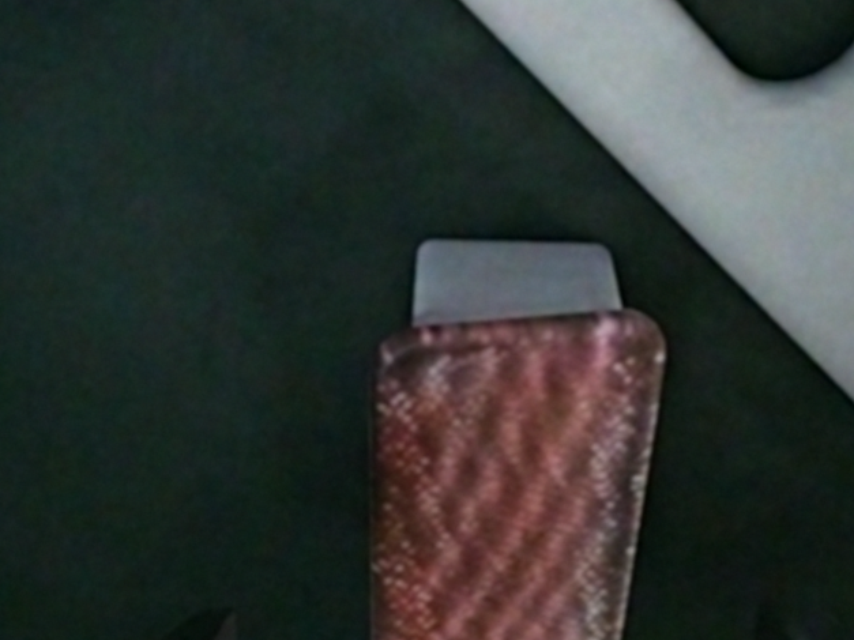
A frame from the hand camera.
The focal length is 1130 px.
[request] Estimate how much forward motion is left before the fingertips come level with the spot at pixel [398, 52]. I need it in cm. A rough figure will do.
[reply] Still 7 centimeters.
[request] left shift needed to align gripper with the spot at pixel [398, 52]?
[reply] yes
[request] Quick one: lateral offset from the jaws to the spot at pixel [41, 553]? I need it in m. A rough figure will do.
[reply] Should be 0.09 meters left.
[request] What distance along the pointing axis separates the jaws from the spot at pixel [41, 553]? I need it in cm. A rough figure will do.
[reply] 7 centimeters from the fingertips.
